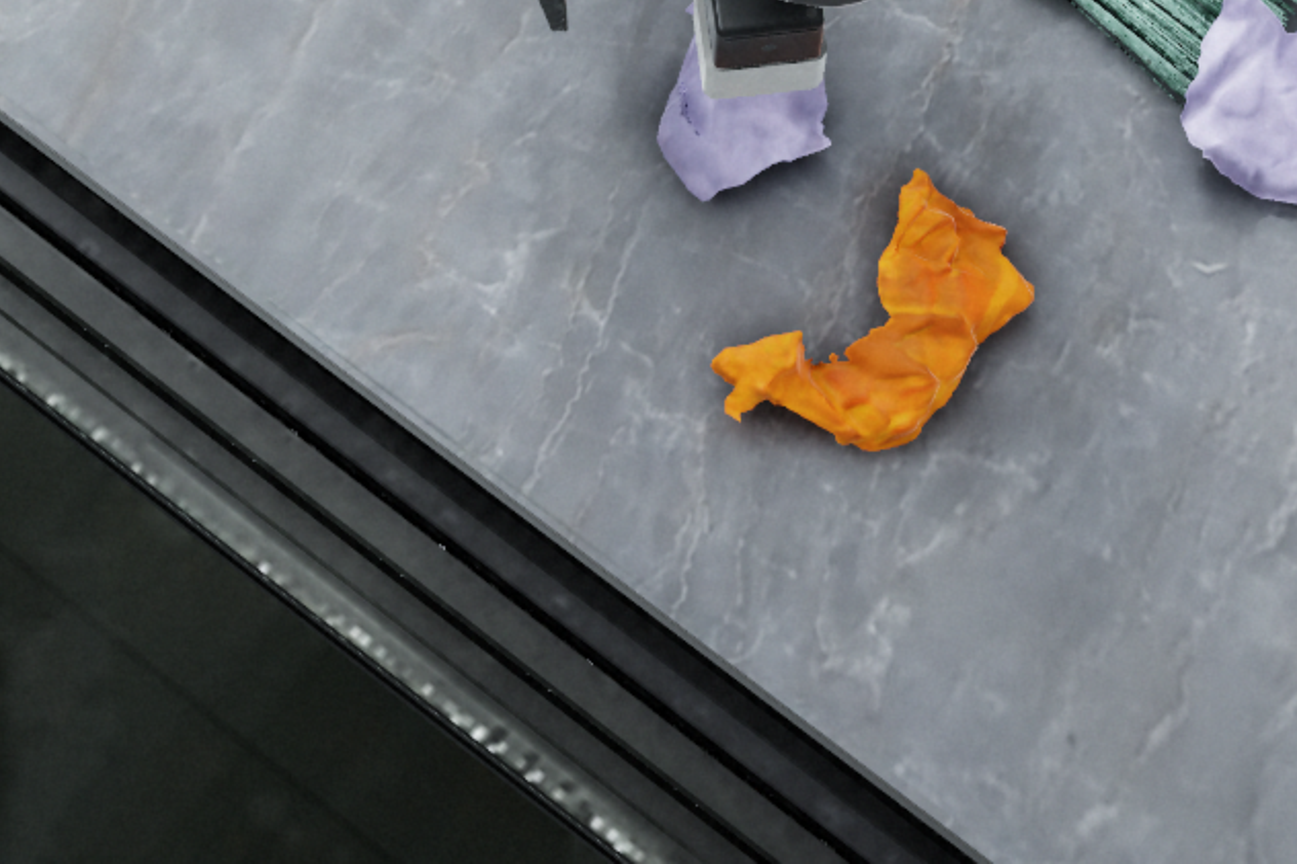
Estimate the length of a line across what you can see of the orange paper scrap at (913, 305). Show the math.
Physical span ≈ 8.4 cm
Opposite edges: (798, 413), (998, 226)
Apparent span = √((998 − 798)² + (413 − 226)²) = 274 px
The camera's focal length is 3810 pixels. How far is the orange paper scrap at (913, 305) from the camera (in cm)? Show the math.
Depth = focal length × physical span / apparent span = 3810 × 8.4 / 274 = 116.8 cm
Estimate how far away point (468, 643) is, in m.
1.15
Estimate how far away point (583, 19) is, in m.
1.17
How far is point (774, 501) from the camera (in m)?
1.12
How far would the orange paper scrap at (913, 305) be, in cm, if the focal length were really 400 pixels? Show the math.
Depth = focal length × physical span / apparent span = 400 × 8.4 / 274 = 12.3 cm
